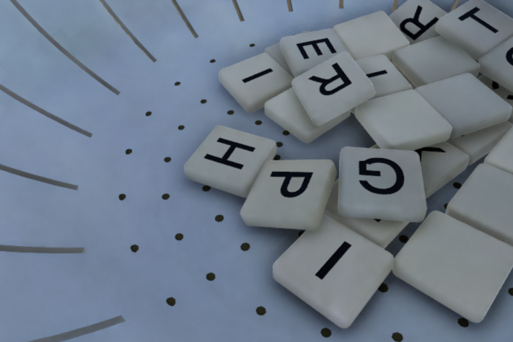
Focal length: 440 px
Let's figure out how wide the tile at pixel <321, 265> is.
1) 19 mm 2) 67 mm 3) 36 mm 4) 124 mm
1
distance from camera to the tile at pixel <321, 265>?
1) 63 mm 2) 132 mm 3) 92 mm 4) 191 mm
3
